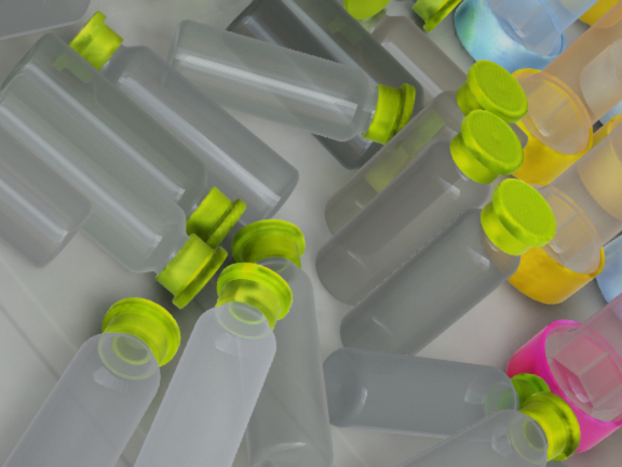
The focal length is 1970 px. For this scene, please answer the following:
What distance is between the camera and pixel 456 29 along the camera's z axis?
600 mm

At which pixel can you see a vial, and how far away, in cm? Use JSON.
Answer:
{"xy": [206, 55], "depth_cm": 48.9}

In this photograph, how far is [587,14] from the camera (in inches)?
25.55

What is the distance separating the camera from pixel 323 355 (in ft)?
1.577

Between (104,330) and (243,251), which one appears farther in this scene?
(243,251)

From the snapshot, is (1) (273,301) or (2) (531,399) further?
(2) (531,399)

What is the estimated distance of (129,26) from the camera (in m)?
0.507

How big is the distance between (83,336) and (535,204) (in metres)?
0.108

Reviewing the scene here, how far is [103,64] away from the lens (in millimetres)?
471

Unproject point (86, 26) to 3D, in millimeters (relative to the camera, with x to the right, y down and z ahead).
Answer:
(-53, -49, 469)

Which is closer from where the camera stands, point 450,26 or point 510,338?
point 510,338

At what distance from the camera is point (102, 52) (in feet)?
1.546

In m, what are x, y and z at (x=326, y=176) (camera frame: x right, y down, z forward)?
(0.004, -0.015, 0.522)

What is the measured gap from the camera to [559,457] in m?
0.483

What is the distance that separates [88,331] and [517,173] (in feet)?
0.586

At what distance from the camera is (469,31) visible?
59.6 cm

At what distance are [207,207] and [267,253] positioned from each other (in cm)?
1.8

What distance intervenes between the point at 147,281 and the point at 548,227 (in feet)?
0.307
